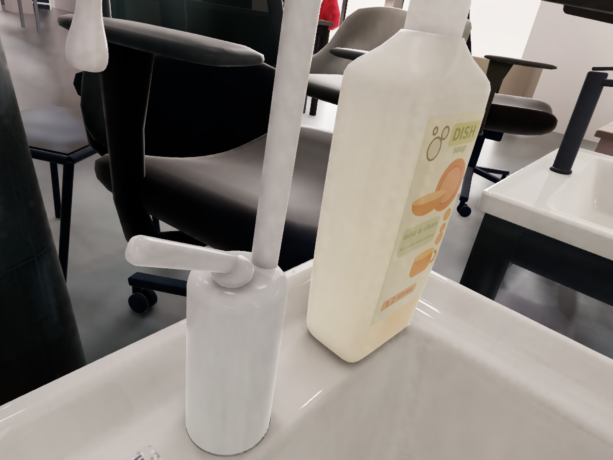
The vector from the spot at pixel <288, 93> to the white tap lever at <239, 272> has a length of 0.087 m.
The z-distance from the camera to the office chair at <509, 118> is 1.769 m.
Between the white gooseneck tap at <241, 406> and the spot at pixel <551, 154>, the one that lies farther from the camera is the spot at pixel <551, 154>.
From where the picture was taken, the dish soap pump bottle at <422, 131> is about 0.244 m away.
